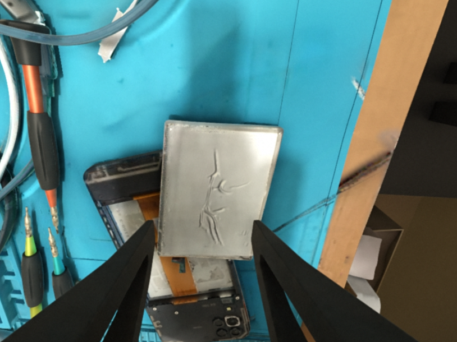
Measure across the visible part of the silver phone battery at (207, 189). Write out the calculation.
Real size ≈ 6.0 cm
Opposite edges: (160, 187), (268, 193)
Size in pixels = sqrt((268 - 160)^2 + (193 - 187)^2) = 108 px
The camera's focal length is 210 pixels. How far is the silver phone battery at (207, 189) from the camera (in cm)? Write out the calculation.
Depth = focal length * real size / size in pixels = 210 * 6.0 / 108 = 11.7 cm
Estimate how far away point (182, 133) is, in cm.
10.4
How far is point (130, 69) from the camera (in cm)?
11.0
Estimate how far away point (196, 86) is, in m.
0.11
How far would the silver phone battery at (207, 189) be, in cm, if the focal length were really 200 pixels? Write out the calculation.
Depth = focal length * real size / size in pixels = 200 * 6.0 / 108 = 11.1 cm
